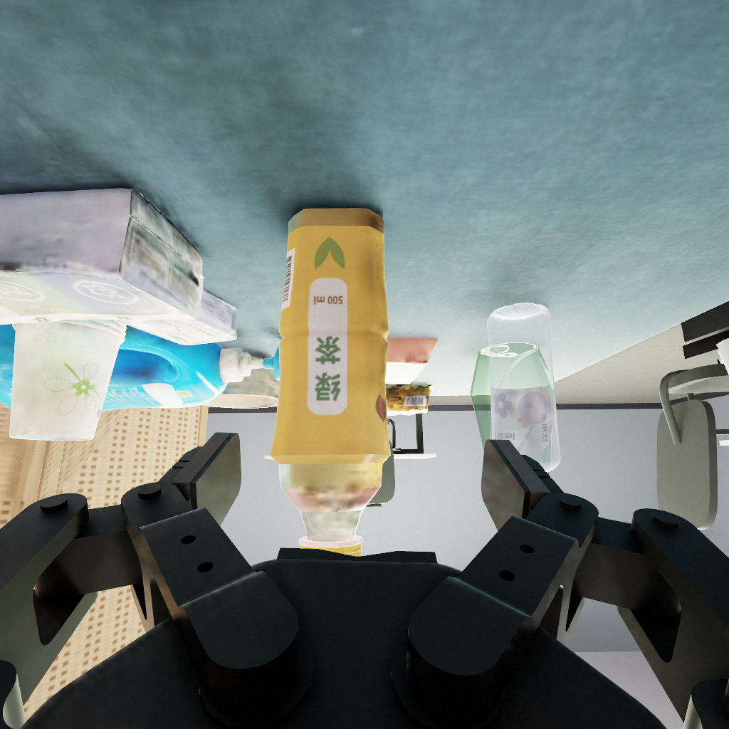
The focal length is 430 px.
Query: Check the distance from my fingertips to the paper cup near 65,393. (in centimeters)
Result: approx 27.1 cm
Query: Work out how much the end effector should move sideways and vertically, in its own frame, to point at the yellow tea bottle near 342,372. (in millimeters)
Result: The gripper should go 11 mm left and 12 mm up.
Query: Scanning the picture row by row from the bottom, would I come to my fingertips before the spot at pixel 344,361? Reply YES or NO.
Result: YES.
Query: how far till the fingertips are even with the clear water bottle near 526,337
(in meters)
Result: 0.234 m in the pointing direction.
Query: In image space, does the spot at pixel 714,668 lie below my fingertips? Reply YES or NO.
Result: YES.
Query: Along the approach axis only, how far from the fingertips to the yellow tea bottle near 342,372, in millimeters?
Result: About 71 mm, forward only.
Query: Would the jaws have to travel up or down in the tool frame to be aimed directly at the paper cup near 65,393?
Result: In the gripper's own frame, pointing straight at the paper cup near 65,393 requires the gripper to move down.
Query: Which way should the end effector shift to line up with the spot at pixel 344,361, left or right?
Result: Hmm, left.
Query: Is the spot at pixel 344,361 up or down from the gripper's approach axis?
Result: For pointing at the spot at pixel 344,361, the required vertical shift in the gripper's own frame is up.
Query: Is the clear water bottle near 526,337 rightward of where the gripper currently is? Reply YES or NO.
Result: YES
